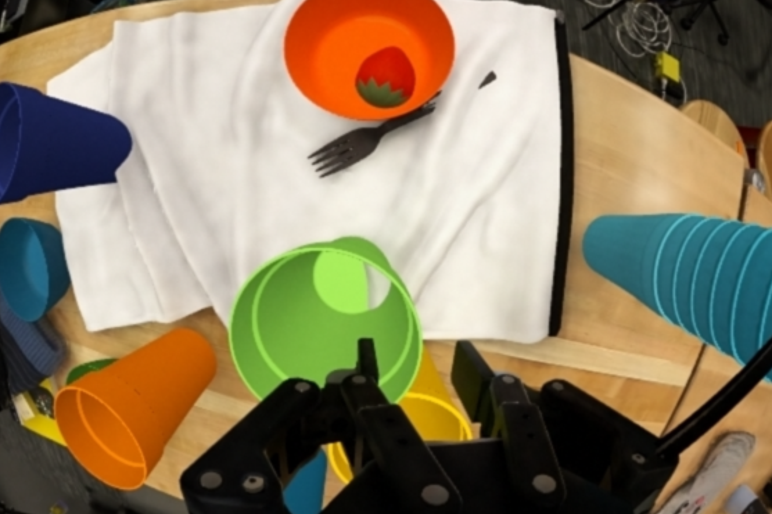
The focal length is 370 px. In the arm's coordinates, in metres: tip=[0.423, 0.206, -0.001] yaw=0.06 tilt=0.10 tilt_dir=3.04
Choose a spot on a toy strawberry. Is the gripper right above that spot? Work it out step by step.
Toy strawberry: pixel (377, 85)
Spot straight below the gripper: (410, 342)
Gap right in the picture ≈ -0.026 m
Gap up in the picture ≈ 0.151 m
Picture right, in the arm's axes = (cos(yaw), sin(yaw)) = (cos(0.06), sin(0.06)) = (0.998, 0.060)
Picture up, in the arm's axes = (-sin(yaw), cos(yaw)) = (-0.060, 0.998)
Move = gap right · picture right + gap up · picture up = -0.026 · (0.998, 0.060) + 0.151 · (-0.060, 0.998) = (-0.035, 0.149) m
Target = tip + move = (0.423, 0.206) + (-0.035, 0.149) = (0.388, 0.355) m
Distance to move = √((-0.035)² + 0.149²) = 0.153 m
Lined up (within 0.02 m)? 0.153 ≥ 0.02, so no
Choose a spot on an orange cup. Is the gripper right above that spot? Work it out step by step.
Orange cup: pixel (106, 441)
Spot straight below the gripper: (410, 342)
Gap right in the picture ≈ -0.231 m
Gap up in the picture ≈ -0.118 m
Picture right, in the arm's axes = (cos(yaw), sin(yaw)) = (cos(0.06), sin(0.06)) = (0.998, 0.060)
Picture up, in the arm's axes = (-sin(yaw), cos(yaw)) = (-0.060, 0.998)
Move = gap right · picture right + gap up · picture up = -0.231 · (0.998, 0.060) + (-0.118) · (-0.060, 0.998) = (-0.223, -0.132) m
Target = tip + move = (0.423, 0.206) + (-0.223, -0.132) = (0.200, 0.074) m
Distance to move = √((-0.223)² + (-0.132)²) = 0.259 m
Lined up (within 0.02 m)? 0.259 ≥ 0.02, so no
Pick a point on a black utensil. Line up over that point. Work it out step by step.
Black utensil: pixel (363, 136)
Spot straight below the gripper: (410, 342)
Gap right in the picture ≈ -0.037 m
Gap up in the picture ≈ 0.120 m
Picture right, in the arm's axes = (cos(yaw), sin(yaw)) = (cos(0.06), sin(0.06)) = (0.998, 0.060)
Picture up, in the arm's axes = (-sin(yaw), cos(yaw)) = (-0.060, 0.998)
Move = gap right · picture right + gap up · picture up = -0.037 · (0.998, 0.060) + 0.120 · (-0.060, 0.998) = (-0.044, 0.118) m
Target = tip + move = (0.423, 0.206) + (-0.044, 0.118) = (0.379, 0.324) m
Distance to move = √((-0.044)² + 0.118²) = 0.126 m
Lined up already (within 0.02 m)? 0.126 ≥ 0.02, so no
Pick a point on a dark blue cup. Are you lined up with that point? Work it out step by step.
Dark blue cup: pixel (53, 136)
Spot straight below the gripper: (410, 342)
Gap right in the picture ≈ -0.242 m
Gap up in the picture ≈ 0.120 m
Picture right, in the arm's axes = (cos(yaw), sin(yaw)) = (cos(0.06), sin(0.06)) = (0.998, 0.060)
Picture up, in the arm's axes = (-sin(yaw), cos(yaw)) = (-0.060, 0.998)
Move = gap right · picture right + gap up · picture up = -0.242 · (0.998, 0.060) + 0.120 · (-0.060, 0.998) = (-0.249, 0.105) m
Target = tip + move = (0.423, 0.206) + (-0.249, 0.105) = (0.174, 0.311) m
Distance to move = √((-0.249)² + 0.105²) = 0.270 m
Lined up (within 0.02 m)? 0.270 ≥ 0.02, so no
